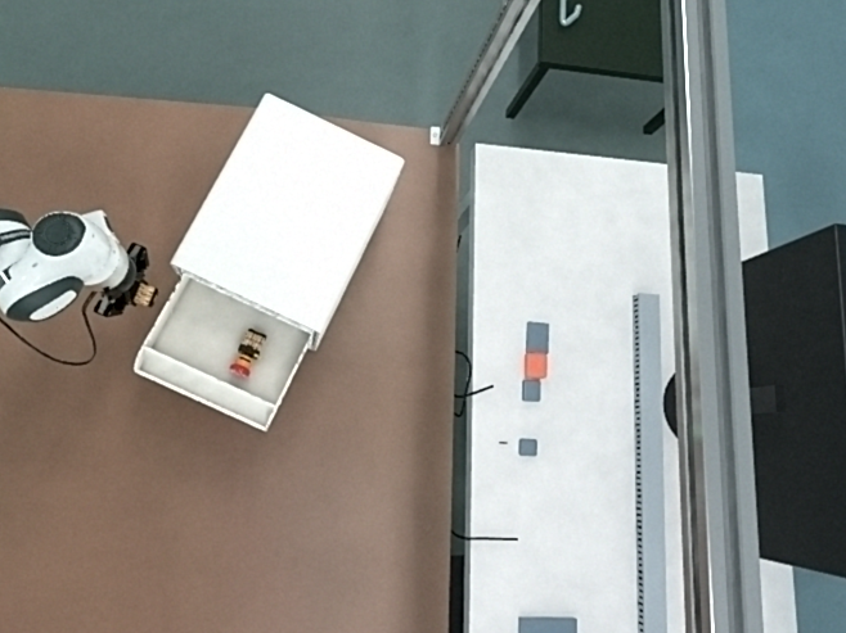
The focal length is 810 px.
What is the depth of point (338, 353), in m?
1.693
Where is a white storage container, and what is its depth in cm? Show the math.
Pixel: (298, 176)
Edges: (197, 400), (331, 124)
Size in pixels = √((331 − 197)² + (400 − 124)²) = 307 px
True size ≈ 56.1 cm
Distance = focal length × true size ÷ size in pixels = 810 × 56.1 ÷ 307 = 148.0 cm
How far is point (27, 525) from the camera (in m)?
1.513
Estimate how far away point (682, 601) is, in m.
1.713
